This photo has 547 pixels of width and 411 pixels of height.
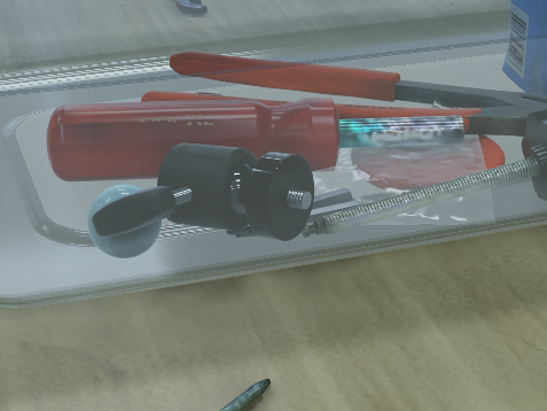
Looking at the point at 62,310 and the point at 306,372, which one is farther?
the point at 62,310

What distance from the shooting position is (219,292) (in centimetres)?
41.9

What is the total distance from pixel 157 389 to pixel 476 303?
0.109 m

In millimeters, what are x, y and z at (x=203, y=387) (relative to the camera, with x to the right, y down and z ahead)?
(-20, 52, 370)

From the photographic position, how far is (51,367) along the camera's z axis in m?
0.380

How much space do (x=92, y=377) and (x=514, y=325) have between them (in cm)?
13.1

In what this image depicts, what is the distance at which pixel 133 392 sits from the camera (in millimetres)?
369

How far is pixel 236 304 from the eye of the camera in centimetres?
41.1

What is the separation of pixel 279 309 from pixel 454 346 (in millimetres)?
58

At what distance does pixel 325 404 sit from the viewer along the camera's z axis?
362mm

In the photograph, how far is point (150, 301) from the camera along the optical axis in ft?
1.357

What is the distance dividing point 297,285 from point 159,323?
49mm

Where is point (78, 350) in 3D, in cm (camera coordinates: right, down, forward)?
(-5.9, 4.4, 38.8)

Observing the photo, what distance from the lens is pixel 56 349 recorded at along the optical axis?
38.9 centimetres

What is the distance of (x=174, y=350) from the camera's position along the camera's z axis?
0.388 m

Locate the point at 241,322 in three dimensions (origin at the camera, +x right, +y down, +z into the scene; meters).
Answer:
(-0.010, 0.036, 0.402)

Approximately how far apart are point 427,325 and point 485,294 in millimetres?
28

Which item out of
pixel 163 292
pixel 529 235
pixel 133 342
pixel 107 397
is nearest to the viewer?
pixel 107 397

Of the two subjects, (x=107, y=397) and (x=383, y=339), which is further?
(x=383, y=339)

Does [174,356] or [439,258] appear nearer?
[174,356]

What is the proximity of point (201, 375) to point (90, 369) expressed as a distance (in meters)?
0.033

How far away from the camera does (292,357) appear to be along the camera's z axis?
384 mm

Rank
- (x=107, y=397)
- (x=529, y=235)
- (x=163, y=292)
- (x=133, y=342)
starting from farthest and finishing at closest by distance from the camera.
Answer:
(x=529, y=235) → (x=163, y=292) → (x=133, y=342) → (x=107, y=397)
